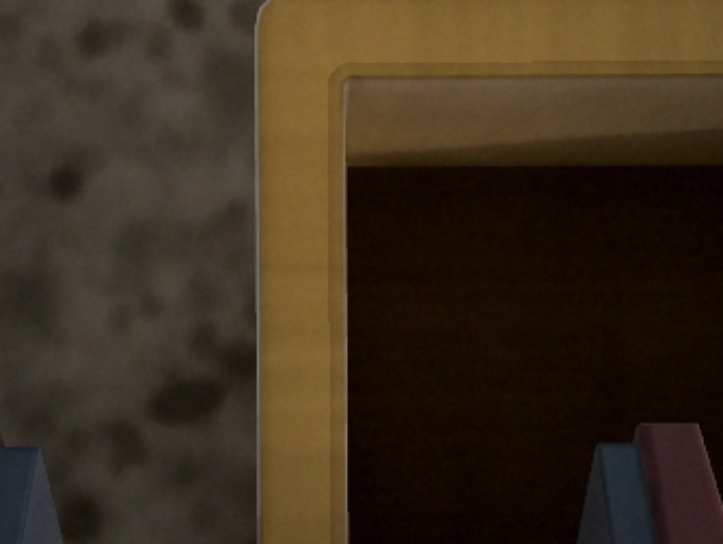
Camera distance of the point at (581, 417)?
9 in
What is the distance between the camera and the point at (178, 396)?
9 in
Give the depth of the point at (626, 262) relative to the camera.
9 in
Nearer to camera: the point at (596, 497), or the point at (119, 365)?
the point at (596, 497)
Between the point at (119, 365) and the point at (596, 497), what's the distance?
6 in
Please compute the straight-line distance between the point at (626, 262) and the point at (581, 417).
1 in
